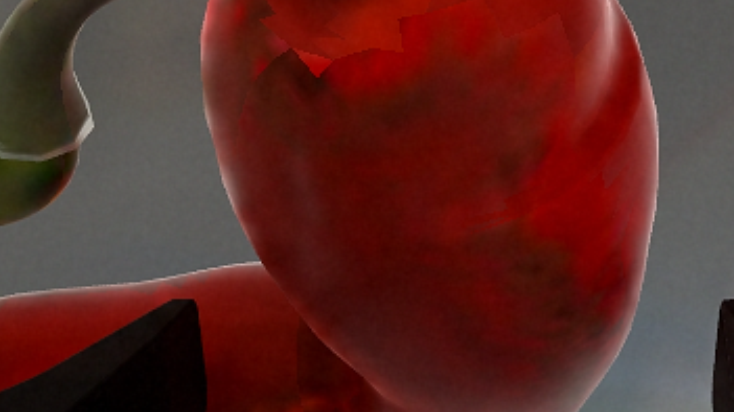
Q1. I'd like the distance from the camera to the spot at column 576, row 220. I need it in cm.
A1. 12.2 cm

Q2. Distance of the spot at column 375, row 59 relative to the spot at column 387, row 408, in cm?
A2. 5.6 cm

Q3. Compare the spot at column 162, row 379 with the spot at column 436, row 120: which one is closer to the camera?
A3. the spot at column 436, row 120

